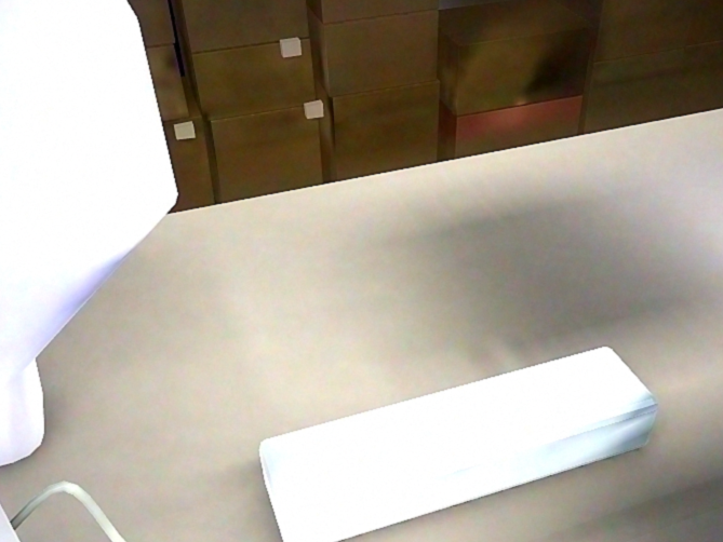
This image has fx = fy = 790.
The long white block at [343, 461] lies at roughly 451 mm from the camera.
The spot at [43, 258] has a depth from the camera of 454 mm.
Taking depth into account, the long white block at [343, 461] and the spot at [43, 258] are 202 mm apart.
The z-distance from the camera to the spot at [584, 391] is 485 mm.
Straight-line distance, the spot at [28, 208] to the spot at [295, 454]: 197 mm.
